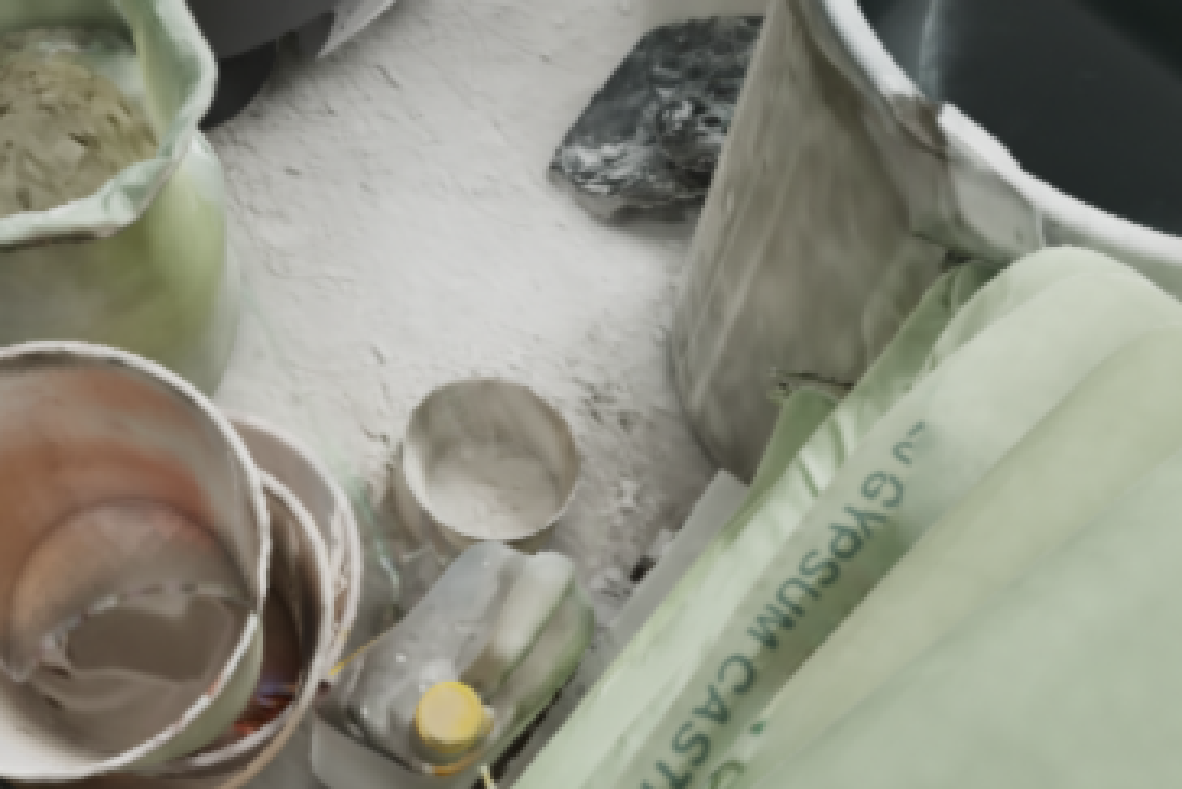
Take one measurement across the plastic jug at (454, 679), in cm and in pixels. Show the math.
Physical span ≈ 11.8 cm
Edge pixels: (396, 626), (518, 737)
Apparent span = sqrt((518 - 396)^2 + (737 - 626)^2) = 165 px
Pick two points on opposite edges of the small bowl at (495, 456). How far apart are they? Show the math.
Physical span ≈ 15.7 cm
Edge pixels: (402, 465), (581, 465)
Apparent span = 581 - 402 = 179 px
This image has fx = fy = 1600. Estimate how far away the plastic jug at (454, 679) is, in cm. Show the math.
Depth = focal length * physical span / apparent span = 1600 * 11.8 / 165 = 114.4 cm
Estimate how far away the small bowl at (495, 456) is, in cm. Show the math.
Depth = focal length * physical span / apparent span = 1600 * 15.7 / 179 = 140.3 cm
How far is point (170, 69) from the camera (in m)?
1.02
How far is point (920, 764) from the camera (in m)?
0.65
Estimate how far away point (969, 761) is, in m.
0.65
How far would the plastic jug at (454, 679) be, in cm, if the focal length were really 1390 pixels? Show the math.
Depth = focal length * physical span / apparent span = 1390 * 11.8 / 165 = 99.4 cm
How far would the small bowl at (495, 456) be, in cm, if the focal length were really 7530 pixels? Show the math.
Depth = focal length * physical span / apparent span = 7530 * 15.7 / 179 = 660.5 cm
